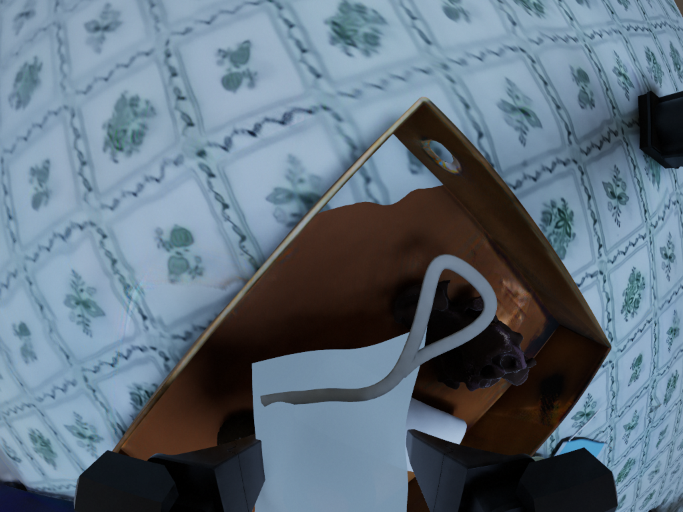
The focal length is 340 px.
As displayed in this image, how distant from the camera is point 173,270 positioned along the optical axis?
0.677 feet

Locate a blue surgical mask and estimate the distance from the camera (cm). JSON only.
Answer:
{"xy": [579, 443], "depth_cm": 26.1}

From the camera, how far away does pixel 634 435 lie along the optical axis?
0.285 m

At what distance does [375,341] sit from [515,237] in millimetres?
113

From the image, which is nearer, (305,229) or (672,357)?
(305,229)

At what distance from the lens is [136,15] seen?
0.178 metres

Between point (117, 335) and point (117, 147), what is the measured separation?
135 millimetres

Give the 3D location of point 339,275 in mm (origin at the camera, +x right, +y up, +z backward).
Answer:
(-1, -12, -215)

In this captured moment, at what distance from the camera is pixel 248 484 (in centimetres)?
11.8

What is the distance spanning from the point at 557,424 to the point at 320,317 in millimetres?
180

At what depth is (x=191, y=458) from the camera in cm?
9.8

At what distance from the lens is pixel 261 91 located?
196mm

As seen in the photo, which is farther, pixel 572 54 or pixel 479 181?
pixel 572 54

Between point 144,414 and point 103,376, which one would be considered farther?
point 103,376

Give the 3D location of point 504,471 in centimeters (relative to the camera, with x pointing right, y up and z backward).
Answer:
(5.7, -7.6, -9.3)

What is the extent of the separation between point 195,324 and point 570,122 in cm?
32.5

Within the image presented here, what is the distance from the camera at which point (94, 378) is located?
0.210 meters

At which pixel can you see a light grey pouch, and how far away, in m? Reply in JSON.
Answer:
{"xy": [339, 416], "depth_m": 0.154}

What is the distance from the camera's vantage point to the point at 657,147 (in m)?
0.213
